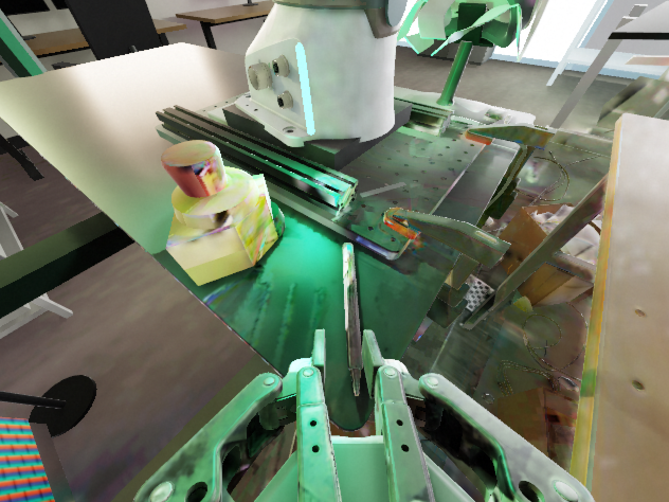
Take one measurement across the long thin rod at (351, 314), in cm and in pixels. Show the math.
True size ≈ 12.7 cm
Opposite edges: (347, 242), (356, 395)
Apparent size = √((356 - 347)² + (395 - 242)²) = 153 px
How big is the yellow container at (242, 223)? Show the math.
True size ≈ 11.0 cm
Opposite edges: (191, 141), (238, 270)
Apparent size = √((238 - 191)² + (270 - 141)²) = 137 px
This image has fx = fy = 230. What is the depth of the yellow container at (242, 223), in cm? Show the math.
Distance = focal length · true size / apparent size = 230 · 11.0 / 137 = 18.5 cm
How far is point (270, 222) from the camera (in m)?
0.225
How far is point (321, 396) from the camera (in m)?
0.101
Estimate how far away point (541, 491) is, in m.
0.069
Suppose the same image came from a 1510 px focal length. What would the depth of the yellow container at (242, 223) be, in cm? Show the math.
Distance = focal length · true size / apparent size = 1510 · 11.0 / 137 = 121.2 cm
